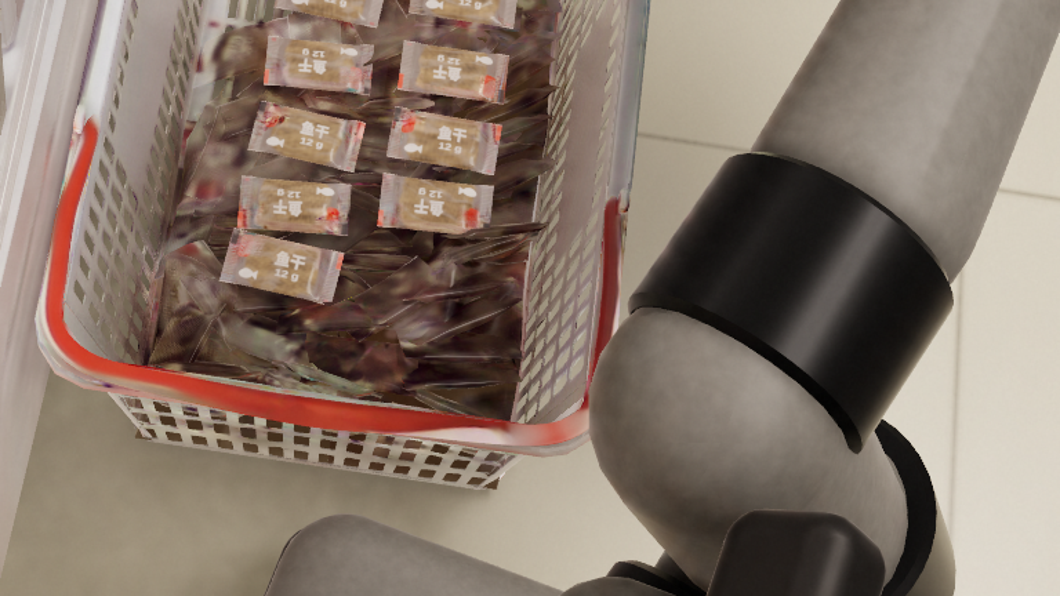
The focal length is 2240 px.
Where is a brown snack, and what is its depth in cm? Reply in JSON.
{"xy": [435, 206], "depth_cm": 145.4}
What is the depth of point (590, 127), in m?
1.422
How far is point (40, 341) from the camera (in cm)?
125.6
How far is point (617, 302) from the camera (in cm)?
130.3
